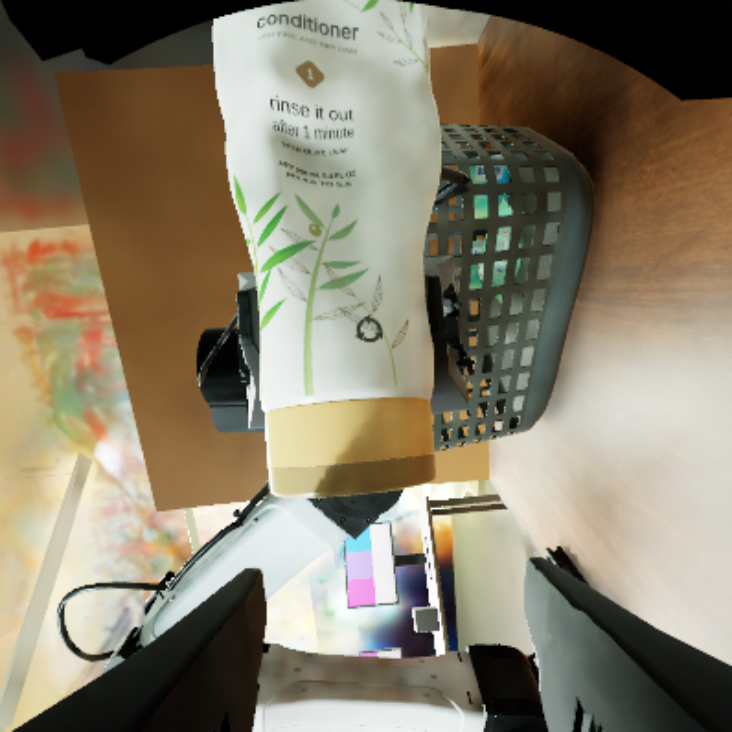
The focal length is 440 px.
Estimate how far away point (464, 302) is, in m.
0.437
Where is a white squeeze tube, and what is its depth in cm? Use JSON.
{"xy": [300, 65], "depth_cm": 12.8}
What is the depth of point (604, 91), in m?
0.393
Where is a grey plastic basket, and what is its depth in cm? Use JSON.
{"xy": [519, 333], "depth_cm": 47.5}
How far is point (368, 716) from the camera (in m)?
0.360
